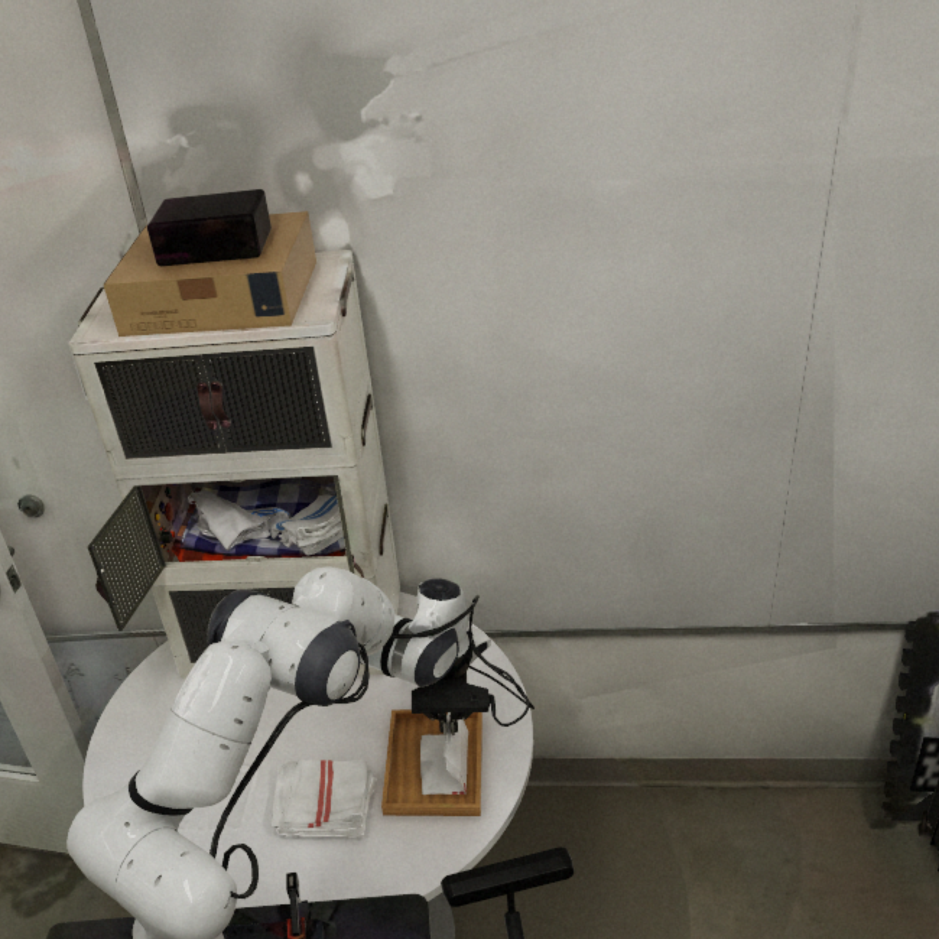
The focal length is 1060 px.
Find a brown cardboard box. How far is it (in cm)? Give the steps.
Location: (137, 296)
Opposite edges: (104, 284), (314, 267)
Apparent span = √((314 - 104)² + (284 - 267)²) = 211 px
Physical span ≈ 37.3 cm
Distance from the camera = focal length · physical span / apparent span = 1060 · 37.3 / 211 = 187.4 cm
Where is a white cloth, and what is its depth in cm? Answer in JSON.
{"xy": [237, 525], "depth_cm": 212.7}
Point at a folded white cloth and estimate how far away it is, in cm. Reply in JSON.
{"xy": [445, 760], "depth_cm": 202.9}
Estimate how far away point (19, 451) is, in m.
2.396
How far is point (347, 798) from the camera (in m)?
1.976
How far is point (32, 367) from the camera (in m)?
2.250
